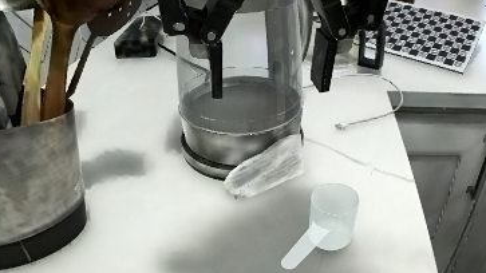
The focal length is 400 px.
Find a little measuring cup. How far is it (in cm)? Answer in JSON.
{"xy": [339, 204], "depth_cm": 36.9}
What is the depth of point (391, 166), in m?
0.46
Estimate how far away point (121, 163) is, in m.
0.48
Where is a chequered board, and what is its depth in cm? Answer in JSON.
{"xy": [423, 38], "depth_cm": 79.0}
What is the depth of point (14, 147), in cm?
28.0
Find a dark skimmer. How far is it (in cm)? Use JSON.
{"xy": [118, 20], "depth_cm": 34.6}
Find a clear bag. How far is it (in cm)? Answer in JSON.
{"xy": [284, 162], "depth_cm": 44.9}
